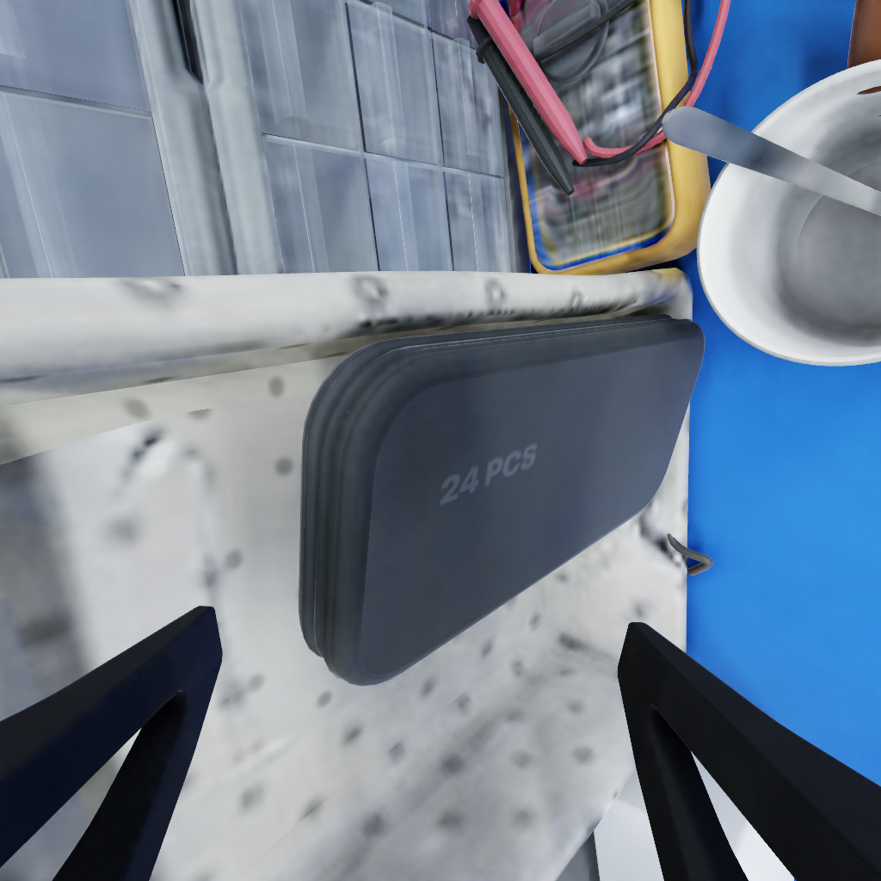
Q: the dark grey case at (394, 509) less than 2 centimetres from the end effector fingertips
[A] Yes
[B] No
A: B
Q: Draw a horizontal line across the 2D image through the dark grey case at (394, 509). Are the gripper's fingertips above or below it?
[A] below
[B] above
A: A
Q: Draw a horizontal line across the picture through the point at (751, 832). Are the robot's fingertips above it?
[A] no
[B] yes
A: B
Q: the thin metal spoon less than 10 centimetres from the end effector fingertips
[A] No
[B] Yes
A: A
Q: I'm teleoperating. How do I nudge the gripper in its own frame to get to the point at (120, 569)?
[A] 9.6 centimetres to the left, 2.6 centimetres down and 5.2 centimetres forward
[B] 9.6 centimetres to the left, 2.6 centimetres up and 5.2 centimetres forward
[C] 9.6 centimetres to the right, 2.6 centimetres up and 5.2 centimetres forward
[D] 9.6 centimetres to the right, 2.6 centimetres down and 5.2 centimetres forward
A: A
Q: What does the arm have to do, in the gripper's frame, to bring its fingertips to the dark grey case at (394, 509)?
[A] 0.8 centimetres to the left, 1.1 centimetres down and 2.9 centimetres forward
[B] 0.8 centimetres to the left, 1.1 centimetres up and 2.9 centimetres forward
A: B
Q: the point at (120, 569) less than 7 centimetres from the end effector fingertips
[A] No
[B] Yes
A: A
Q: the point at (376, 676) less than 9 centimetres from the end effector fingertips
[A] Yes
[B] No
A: A
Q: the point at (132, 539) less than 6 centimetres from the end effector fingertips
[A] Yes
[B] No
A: B
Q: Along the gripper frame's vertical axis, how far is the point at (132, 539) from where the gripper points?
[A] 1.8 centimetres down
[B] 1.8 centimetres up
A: A
